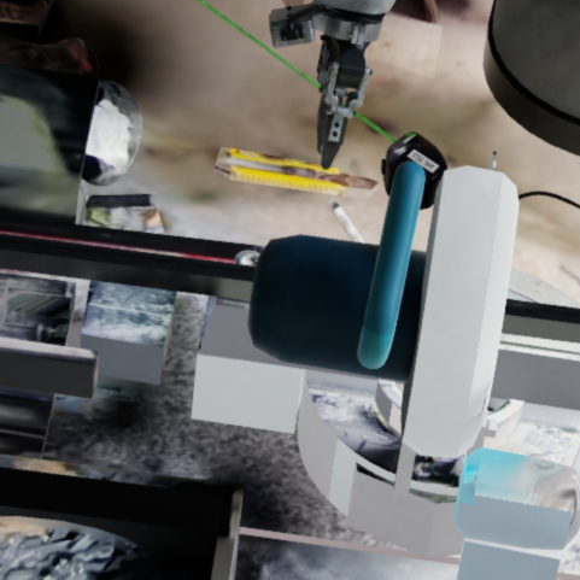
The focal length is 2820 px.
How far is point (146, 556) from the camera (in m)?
2.431
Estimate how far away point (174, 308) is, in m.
2.765
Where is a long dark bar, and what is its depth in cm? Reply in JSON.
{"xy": [27, 361], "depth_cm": 266.9}
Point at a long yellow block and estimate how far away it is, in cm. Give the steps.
Location: (288, 170)
Endpoints: (217, 161), (374, 190)
Span in the image = √((374 - 217)² + (190 - 161)²) = 160 px
True span ≈ 17.0 cm
Distance from the camera = focal length · true span / span in the image = 2820 · 17.0 / 160 = 299.6 cm
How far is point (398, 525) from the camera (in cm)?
260.4
